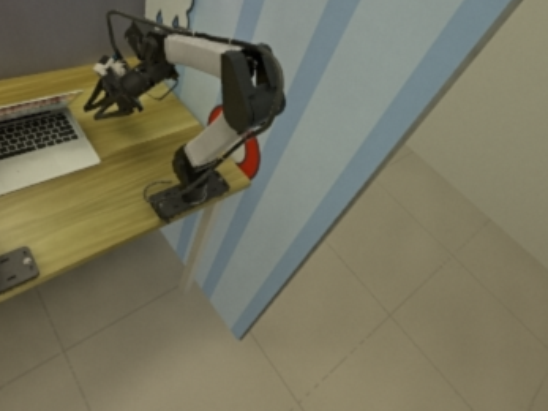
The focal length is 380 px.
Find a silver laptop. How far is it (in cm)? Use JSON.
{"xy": [21, 143], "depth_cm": 90.1}
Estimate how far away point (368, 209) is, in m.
2.104
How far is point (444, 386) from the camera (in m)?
1.561
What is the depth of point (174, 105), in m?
1.140
